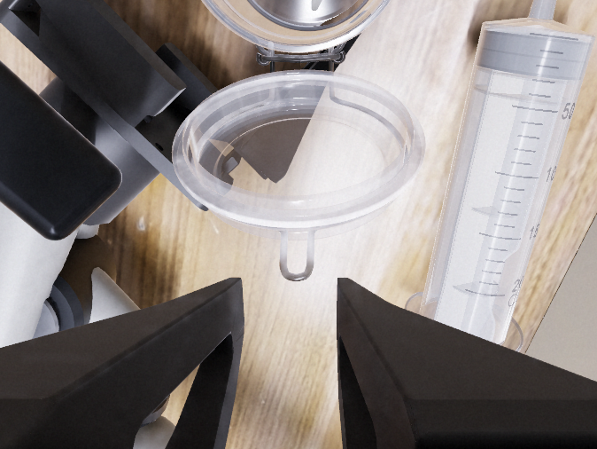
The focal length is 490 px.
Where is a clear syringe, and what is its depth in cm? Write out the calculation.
Pixel: (507, 71)
Edge pixels: (461, 121), (562, 149)
Apparent span = √((562 − 461)² + (149 − 121)²) = 105 px
Actual span ≈ 4.7 cm
Depth = focal length × actual span / apparent span = 490 × 4.7 / 105 = 21.9 cm
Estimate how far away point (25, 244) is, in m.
0.19
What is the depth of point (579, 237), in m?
0.29
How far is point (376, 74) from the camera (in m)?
0.25
